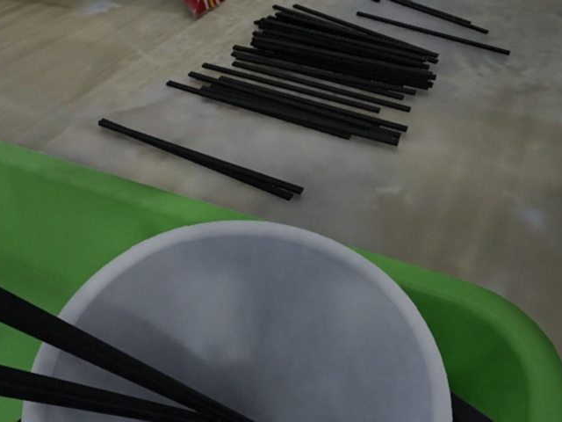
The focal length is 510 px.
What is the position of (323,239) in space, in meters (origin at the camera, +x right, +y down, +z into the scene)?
(0.009, 0.006, 0.107)

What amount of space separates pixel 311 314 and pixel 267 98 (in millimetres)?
210

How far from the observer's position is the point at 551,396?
0.412 ft

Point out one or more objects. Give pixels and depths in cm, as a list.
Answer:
- stick (38, 386): 7.2 cm

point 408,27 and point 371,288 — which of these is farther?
point 408,27

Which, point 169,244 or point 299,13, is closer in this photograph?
point 169,244

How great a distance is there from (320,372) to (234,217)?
0.06 m

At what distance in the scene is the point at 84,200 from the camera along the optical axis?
6.85 inches

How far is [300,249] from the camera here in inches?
4.30

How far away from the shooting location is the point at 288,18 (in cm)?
37.8

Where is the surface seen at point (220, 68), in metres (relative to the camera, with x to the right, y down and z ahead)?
(-0.040, -0.094, 0.335)

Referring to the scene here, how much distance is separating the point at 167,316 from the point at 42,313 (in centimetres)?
4.4

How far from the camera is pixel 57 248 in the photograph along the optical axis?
7.45 inches

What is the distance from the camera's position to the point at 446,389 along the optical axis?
0.08 m

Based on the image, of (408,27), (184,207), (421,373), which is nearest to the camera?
(421,373)

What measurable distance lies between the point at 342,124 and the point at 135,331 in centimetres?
21.1

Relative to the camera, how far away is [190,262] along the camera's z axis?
0.365 feet

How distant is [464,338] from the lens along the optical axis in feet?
0.49
